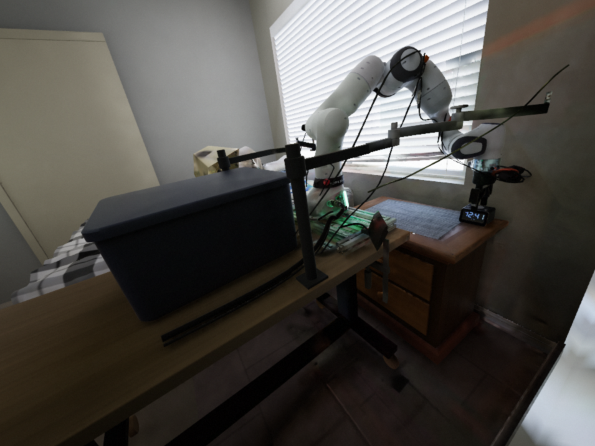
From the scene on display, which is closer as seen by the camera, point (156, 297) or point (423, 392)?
point (156, 297)

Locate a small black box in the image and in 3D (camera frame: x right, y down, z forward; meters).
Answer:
(483, 220), at (0.775, -0.014, 0.929)

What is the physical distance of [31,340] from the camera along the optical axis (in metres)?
0.541

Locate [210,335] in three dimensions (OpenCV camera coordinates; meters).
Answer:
(-0.188, 0.242, 0.484)

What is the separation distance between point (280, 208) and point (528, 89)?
104.8 centimetres

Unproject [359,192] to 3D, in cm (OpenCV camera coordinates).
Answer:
(49.7, -25.1, 177.4)

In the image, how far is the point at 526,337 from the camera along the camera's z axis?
1.104 m

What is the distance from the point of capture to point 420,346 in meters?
1.085

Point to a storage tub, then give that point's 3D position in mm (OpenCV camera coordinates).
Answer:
[235,234], at (-169, 30, 607)

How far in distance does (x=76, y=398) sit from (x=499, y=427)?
1.305 meters

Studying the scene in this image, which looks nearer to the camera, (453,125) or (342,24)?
(453,125)

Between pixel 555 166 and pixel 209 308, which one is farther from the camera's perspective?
pixel 555 166

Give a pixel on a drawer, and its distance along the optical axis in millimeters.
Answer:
(414, 270), 984 millimeters

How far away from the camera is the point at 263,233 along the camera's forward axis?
660 mm

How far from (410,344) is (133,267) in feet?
4.274

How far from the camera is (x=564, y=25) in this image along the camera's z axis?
0.719 metres

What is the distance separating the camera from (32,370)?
1.516 ft

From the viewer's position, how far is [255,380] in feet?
3.214

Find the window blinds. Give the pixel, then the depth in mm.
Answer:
[299, 4], 1684 mm

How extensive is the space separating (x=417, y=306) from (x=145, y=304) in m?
1.059

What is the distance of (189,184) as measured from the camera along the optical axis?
727 mm
